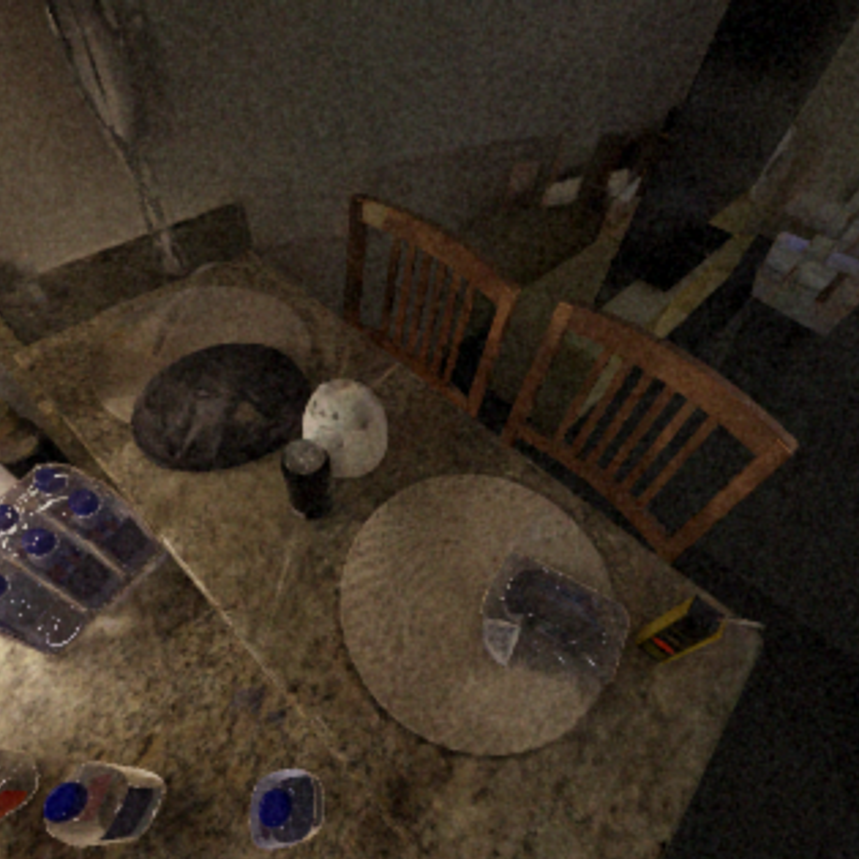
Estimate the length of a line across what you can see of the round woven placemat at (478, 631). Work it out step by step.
Physical span: about 37.1 cm
Opposite edges: (478, 474), (478, 755)
Span in the image = 755 - 474 = 281 px
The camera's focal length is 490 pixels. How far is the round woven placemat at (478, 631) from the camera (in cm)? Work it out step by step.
Depth = focal length * physical span / span in the image = 490 * 37.1 / 281 = 64.7 cm
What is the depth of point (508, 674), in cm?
61.0
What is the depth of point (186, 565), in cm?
66.2
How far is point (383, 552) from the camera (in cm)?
69.2
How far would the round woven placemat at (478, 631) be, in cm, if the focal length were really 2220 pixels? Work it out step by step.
Depth = focal length * physical span / span in the image = 2220 * 37.1 / 281 = 293.1 cm
